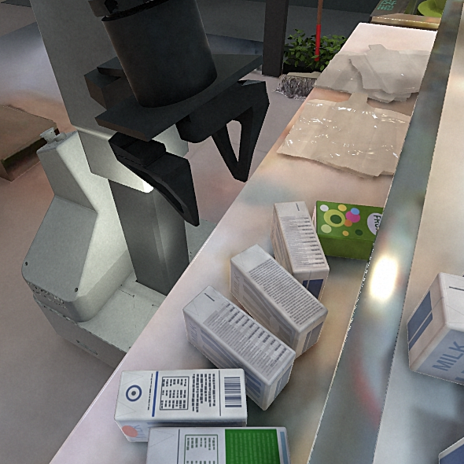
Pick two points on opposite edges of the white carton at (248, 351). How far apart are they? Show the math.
Physical size ~ 11.5 cm
Edge pixels: (192, 299), (284, 385)
Size in the image = sqrt((284 - 192)**2 + (385 - 299)**2) = 126 px
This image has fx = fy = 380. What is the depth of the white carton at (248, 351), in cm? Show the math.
Distance = focal length * physical size / size in the image = 380 * 11.5 / 126 = 34.7 cm
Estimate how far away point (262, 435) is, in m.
0.28
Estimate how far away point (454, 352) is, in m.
0.22
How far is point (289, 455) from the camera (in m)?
0.27
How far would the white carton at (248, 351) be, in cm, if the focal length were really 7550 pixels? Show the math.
Distance = focal length * physical size / size in the image = 7550 * 11.5 / 126 = 689.1 cm
